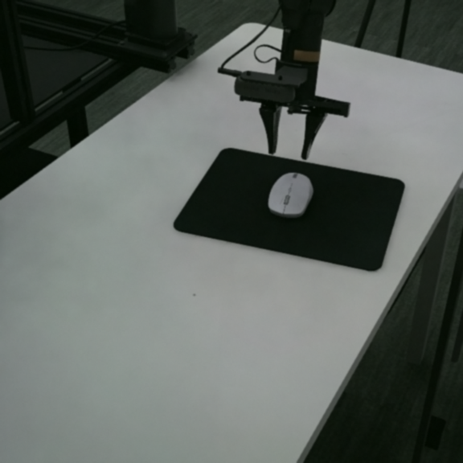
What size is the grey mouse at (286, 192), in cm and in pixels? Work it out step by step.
Actual span ≈ 6.0 cm
Opposite edges: (273, 186), (308, 204)
Apparent span = √((308 − 273)² + (204 − 186)²) = 39 px
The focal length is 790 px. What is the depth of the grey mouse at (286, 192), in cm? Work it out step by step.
Depth = focal length × actual span ÷ apparent span = 790 × 6.0 ÷ 39 = 121.5 cm
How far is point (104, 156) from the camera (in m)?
1.305
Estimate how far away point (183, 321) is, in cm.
101.2
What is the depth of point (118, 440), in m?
0.864
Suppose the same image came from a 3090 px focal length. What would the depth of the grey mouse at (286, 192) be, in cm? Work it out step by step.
Depth = focal length × actual span ÷ apparent span = 3090 × 6.0 ÷ 39 = 475.4 cm
